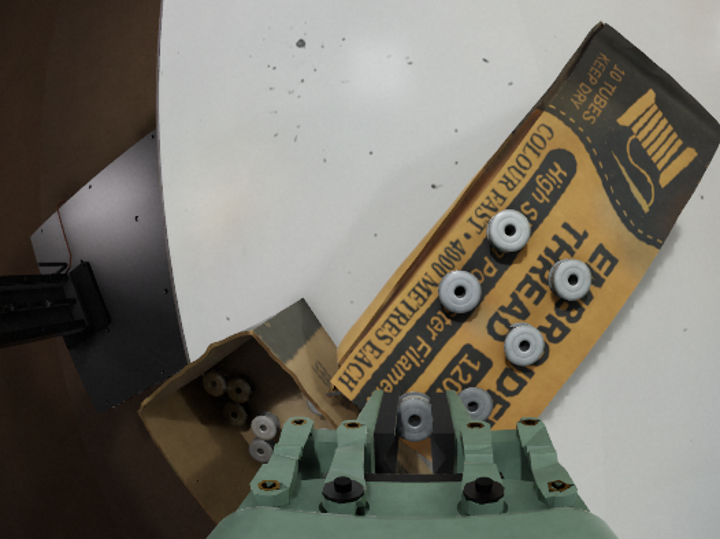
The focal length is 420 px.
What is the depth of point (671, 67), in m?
0.329
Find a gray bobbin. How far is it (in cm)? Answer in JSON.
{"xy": [515, 226], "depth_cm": 21.1}
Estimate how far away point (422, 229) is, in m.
0.322
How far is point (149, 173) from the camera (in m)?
0.826
